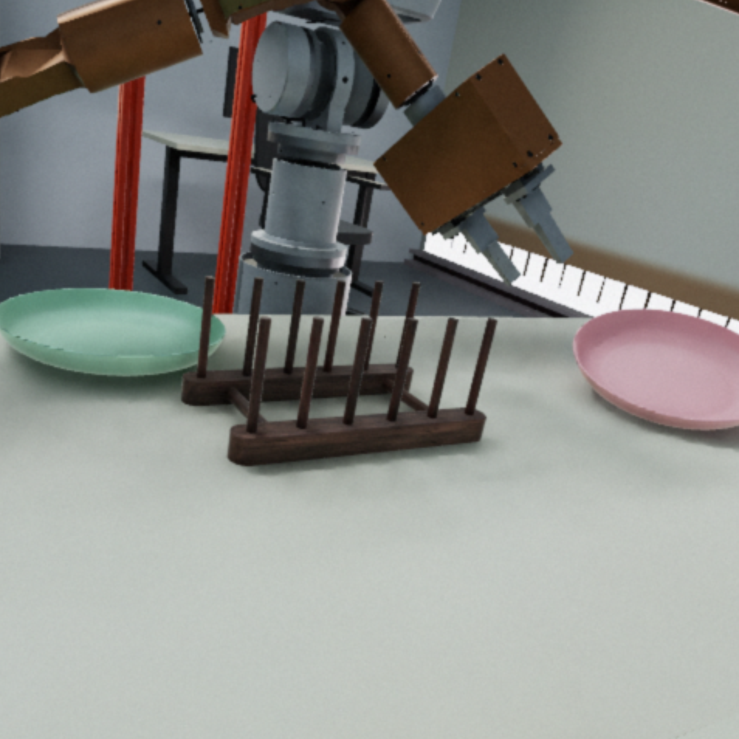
Does the wooden dish rack located at (x=327, y=434) lie beyond 38 in of the camera? Answer: no
Can you tell if the pink plate located at (x=668, y=380) is closer to the camera than point (x=233, y=389)? Answer: no
From the camera's point of view, is the green plate located at (x=124, y=329) or point (x=555, y=374) farther away? Answer: point (x=555, y=374)
Let me know the depth of point (x=343, y=312). [inches] Answer: 40.6 in
Depth to point (x=507, y=326), please. [inches] Answer: 37.9 in
how far is it point (x=507, y=326) to the green plate located at (x=124, y=329)
[inches] Answer: 19.8 in
